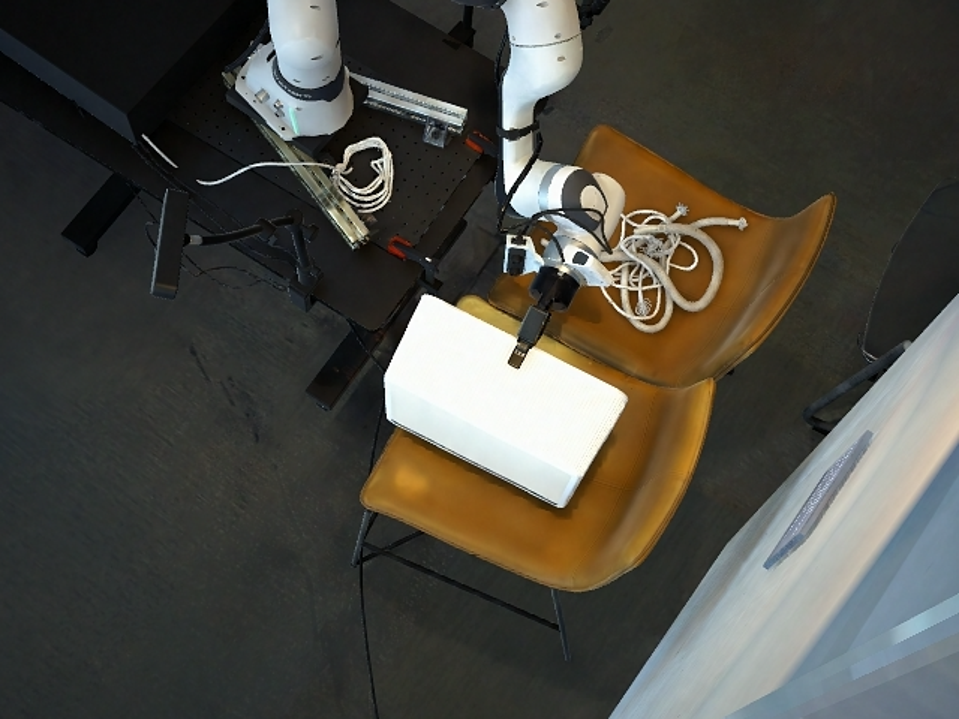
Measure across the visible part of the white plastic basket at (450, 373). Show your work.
True size ≈ 36.7 cm
Edges: (395, 350), (597, 453)
Size in pixels = √((597 − 395)² + (453 − 350)²) = 227 px
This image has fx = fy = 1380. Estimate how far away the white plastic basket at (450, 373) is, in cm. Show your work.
Distance from the camera = focal length × true size ÷ size in pixels = 1380 × 36.7 ÷ 227 = 223.1 cm
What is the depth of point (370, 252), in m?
2.526
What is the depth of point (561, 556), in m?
2.429
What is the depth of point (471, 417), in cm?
221.8
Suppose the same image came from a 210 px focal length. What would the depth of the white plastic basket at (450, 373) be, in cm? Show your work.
Distance from the camera = focal length × true size ÷ size in pixels = 210 × 36.7 ÷ 227 = 34.0 cm
